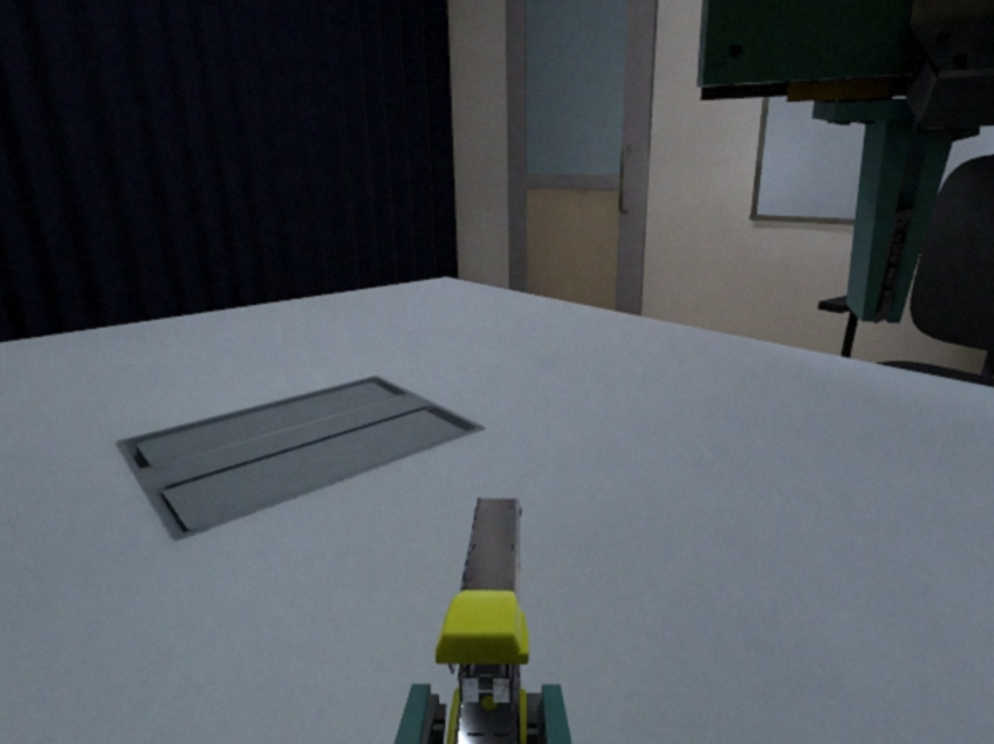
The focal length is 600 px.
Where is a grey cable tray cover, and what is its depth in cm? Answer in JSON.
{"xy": [153, 474], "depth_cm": 71.3}
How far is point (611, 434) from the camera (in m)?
0.808
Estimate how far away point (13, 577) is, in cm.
53.5
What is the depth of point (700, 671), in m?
0.425
